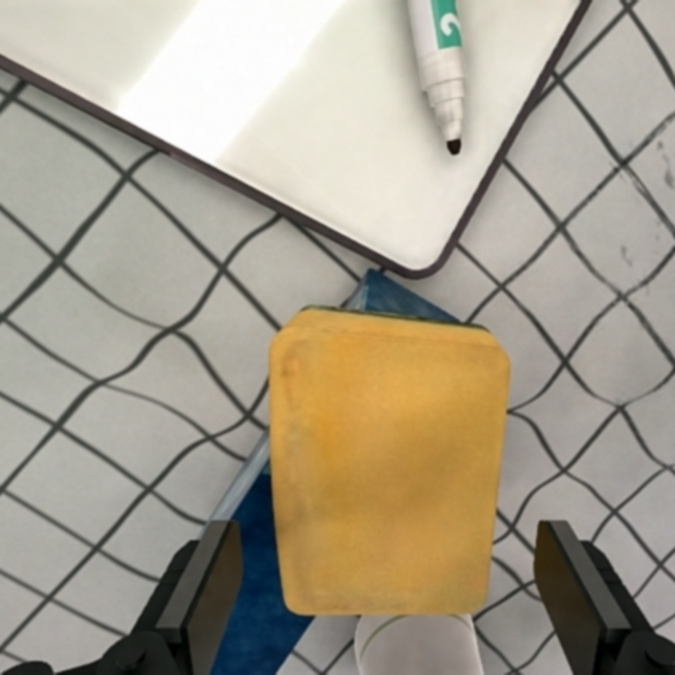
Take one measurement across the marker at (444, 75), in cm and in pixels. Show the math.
Actual span ~ 1.6 cm
Edges: (420, 79), (465, 72)
Apparent span = sqrt((465 - 420)**2 + (79 - 72)**2) = 46 px
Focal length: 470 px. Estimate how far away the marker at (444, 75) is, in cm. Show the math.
Distance from the camera = focal length * actual span / apparent span = 470 * 1.6 / 46 = 16.3 cm
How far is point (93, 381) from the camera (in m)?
0.203
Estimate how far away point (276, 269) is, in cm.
19.8
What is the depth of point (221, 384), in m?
0.210
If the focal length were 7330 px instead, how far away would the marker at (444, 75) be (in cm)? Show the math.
Distance from the camera = focal length * actual span / apparent span = 7330 * 1.6 / 46 = 255.0 cm
